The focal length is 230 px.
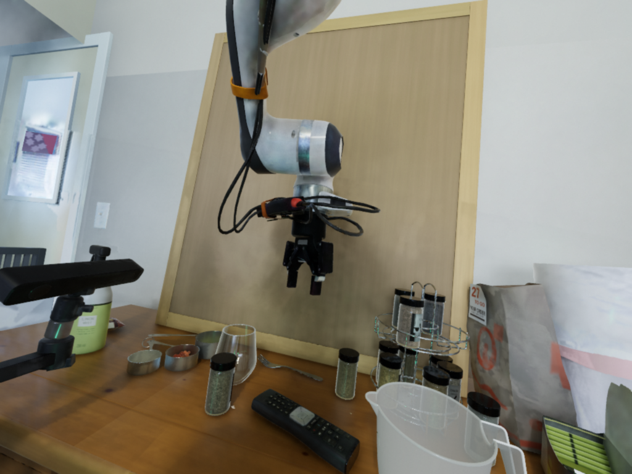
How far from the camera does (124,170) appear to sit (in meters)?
1.03

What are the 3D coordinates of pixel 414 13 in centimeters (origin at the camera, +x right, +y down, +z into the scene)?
(30.3, -68.7, 71.6)

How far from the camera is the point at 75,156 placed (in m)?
1.09

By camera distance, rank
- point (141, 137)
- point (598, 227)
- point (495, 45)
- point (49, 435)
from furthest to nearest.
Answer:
1. point (141, 137)
2. point (495, 45)
3. point (598, 227)
4. point (49, 435)

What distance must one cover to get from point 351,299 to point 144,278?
87.3 centimetres

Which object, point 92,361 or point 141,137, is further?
point 141,137

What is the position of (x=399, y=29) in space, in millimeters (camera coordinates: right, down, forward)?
(258, -645, 722)

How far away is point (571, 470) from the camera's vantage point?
0.32 metres

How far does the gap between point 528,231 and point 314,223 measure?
652 mm

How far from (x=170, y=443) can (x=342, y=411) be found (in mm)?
288

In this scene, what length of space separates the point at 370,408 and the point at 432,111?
763mm

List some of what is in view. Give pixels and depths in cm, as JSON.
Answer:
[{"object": "black remote", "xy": [292, 413], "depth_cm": 39.0}, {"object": "metal measuring cups", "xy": [151, 358], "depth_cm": 54.0}, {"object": "metal spice rack", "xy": [430, 359], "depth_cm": 46.4}, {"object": "spice jar", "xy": [407, 318], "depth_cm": 43.5}]

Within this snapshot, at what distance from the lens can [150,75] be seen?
1.04 m

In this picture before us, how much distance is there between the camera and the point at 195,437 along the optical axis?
0.35 m

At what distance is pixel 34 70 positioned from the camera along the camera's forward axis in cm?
121.1

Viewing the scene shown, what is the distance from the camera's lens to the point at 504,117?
70.9cm

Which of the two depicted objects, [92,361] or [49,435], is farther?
[92,361]

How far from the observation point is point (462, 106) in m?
0.65
